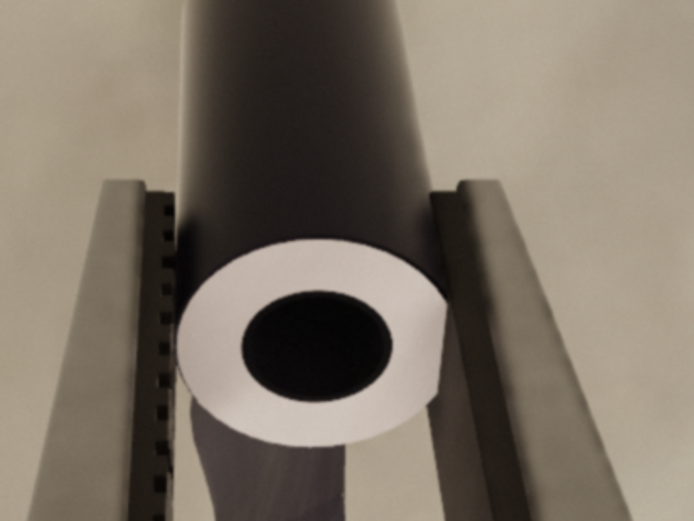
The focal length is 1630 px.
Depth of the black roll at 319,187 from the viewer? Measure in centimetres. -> 15.5
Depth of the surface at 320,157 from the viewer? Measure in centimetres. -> 15.9
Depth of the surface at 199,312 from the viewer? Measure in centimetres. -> 15.4
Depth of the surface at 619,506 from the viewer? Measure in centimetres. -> 13.2
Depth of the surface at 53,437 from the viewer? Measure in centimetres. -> 13.4
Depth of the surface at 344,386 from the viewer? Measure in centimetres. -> 16.2
